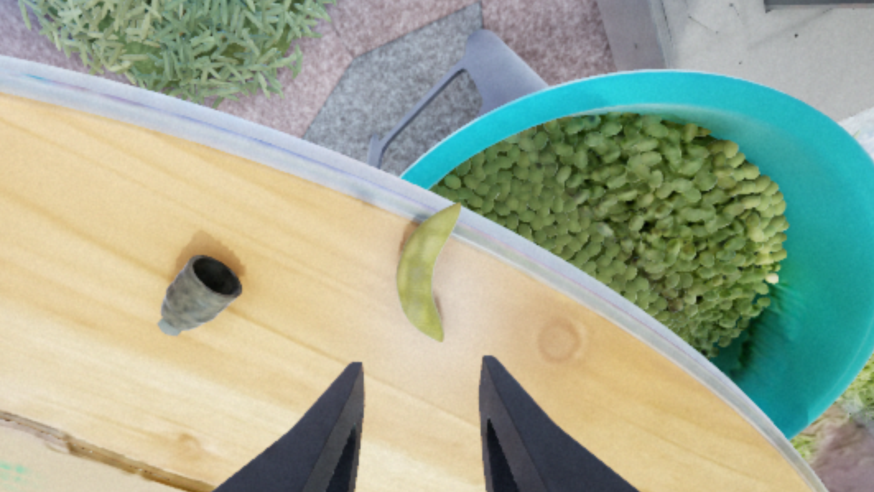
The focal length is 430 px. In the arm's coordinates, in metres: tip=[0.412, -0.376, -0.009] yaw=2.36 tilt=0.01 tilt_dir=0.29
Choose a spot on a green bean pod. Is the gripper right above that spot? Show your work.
Green bean pod: at (428, 246)
Where the gripper would land: (423, 290)
Gap right in the picture ≈ 0.001 m
Gap up in the picture ≈ 0.018 m
Picture right, in the arm's axes = (cos(yaw), sin(yaw)) = (cos(2.36), sin(2.36)) = (-0.710, 0.704)
Picture up, in the arm's axes = (-sin(yaw), cos(yaw)) = (-0.704, -0.710)
Move = gap right × picture right + gap up × picture up = 0.001 × (-0.710, 0.704) + 0.018 × (-0.704, -0.710) = (-0.013, -0.012) m
New position = tip + move = (0.412, -0.376) + (-0.013, -0.012) = (0.399, -0.388) m
Distance to move = √((-0.013)² + (-0.012)²) = 0.018 m
Lined up (within 0.02 m)? 0.018 < 0.02, so yes
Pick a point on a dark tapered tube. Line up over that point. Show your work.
Dark tapered tube: at (178, 310)
Where the gripper would land: (423, 290)
Gap right in the picture ≈ -0.083 m
Gap up in the picture ≈ -0.006 m
Picture right, in the arm's axes = (cos(yaw), sin(yaw)) = (cos(2.36), sin(2.36)) = (-0.710, 0.704)
Picture up, in the arm's axes = (-sin(yaw), cos(yaw)) = (-0.704, -0.710)
Move = gap right × picture right + gap up × picture up = -0.083 × (-0.710, 0.704) + (-0.006) × (-0.704, -0.710) = (0.063, -0.054) m
New position = tip + move = (0.412, -0.376) + (0.063, -0.054) = (0.475, -0.430) m
Distance to move = √(0.063² + (-0.054)²) = 0.083 m
Lined up before moving (within 0.02 m)? 0.083 ≥ 0.02, so no
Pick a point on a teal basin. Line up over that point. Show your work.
Teal basin: at (794, 367)
Where the gripper would land: (423, 290)
Gap right in the picture ≈ 0.286 m
Gap up in the picture ≈ -0.155 m
Picture right, in the arm's axes = (cos(yaw), sin(yaw)) = (cos(2.36), sin(2.36)) = (-0.710, 0.704)
Picture up, in the arm's axes = (-sin(yaw), cos(yaw)) = (-0.704, -0.710)
Move = gap right × picture right + gap up × picture up = 0.286 × (-0.710, 0.704) + (-0.155) × (-0.704, -0.710) = (-0.094, 0.311) m
New position = tip + move = (0.412, -0.376) + (-0.094, 0.311) = (0.318, -0.065) m
Distance to move = √((-0.094)² + 0.311²) = 0.325 m
Lined up before moving (within 0.02 m)? 0.325 ≥ 0.02, so no
